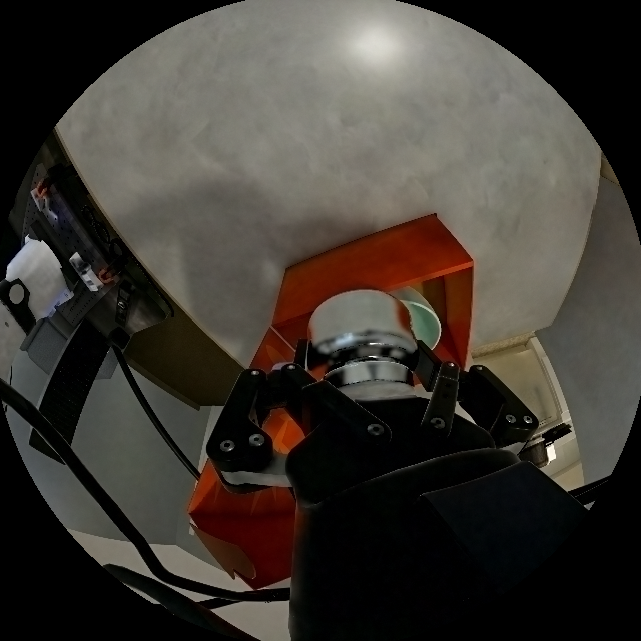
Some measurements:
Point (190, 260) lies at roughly 27.9 centimeters from the camera.
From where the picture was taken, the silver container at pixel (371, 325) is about 12.8 centimeters away.
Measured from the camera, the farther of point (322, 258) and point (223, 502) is point (322, 258).
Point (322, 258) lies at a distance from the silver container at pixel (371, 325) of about 15.6 centimeters.
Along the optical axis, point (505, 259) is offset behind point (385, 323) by 11.7 centimeters.
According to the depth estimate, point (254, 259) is 28.0 centimeters from the camera.
